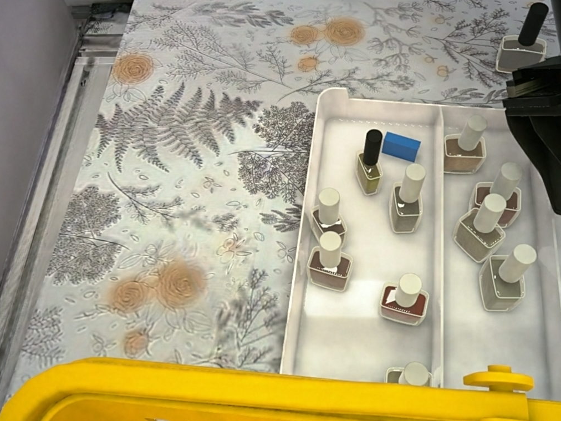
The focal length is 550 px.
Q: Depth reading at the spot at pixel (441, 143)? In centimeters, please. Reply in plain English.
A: Roughly 44cm from the viewpoint.
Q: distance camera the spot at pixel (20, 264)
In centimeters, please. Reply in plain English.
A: Looks like 47cm.
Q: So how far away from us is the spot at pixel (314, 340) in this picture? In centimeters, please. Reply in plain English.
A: Approximately 40cm.
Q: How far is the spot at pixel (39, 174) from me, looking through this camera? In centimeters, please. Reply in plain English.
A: I'd estimate 55cm.
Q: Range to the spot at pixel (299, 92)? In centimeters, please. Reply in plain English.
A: 52cm or so.
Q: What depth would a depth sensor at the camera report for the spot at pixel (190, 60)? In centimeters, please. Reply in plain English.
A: The spot at pixel (190, 60) sits about 55cm away.
